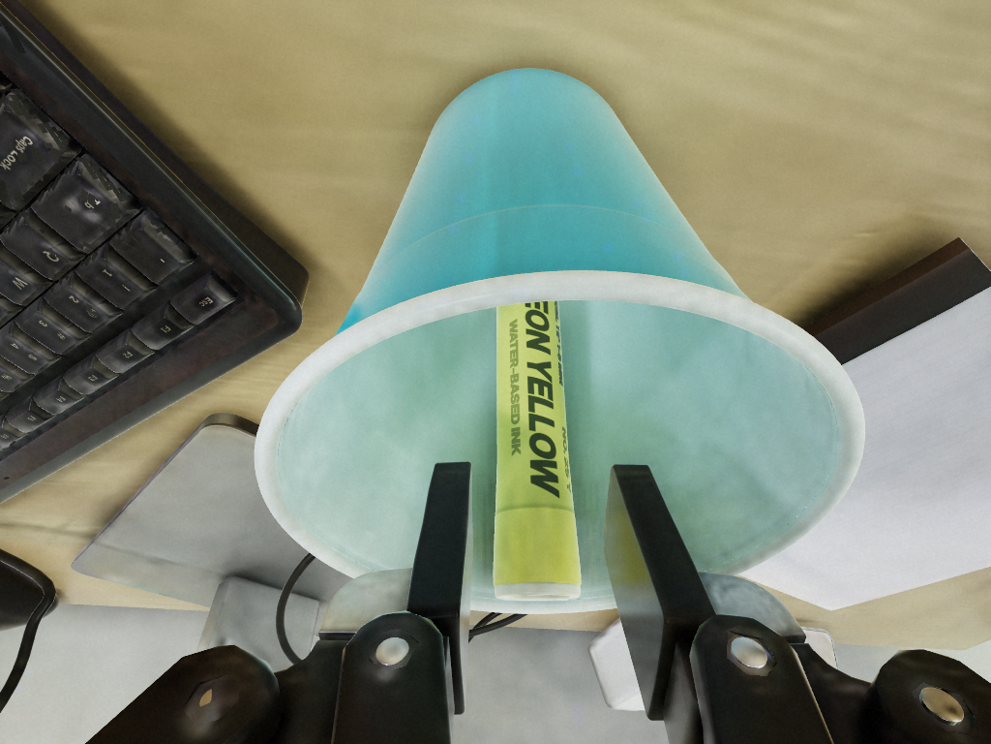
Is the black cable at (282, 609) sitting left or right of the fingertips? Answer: Left
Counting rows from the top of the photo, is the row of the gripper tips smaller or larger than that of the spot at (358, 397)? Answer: Larger
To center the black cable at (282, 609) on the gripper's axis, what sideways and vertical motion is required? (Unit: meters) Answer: Left 0.127 meters, then down 0.177 meters
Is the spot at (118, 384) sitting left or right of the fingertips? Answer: Left
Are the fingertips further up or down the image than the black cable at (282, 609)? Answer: Up
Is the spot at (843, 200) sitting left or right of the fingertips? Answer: Right
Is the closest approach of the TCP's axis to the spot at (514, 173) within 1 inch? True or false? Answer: False
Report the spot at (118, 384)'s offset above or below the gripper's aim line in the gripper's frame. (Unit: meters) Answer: Down 0.022 meters
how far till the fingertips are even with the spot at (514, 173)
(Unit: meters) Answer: 0.011 meters
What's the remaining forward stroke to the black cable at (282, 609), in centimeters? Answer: 13.0 centimeters
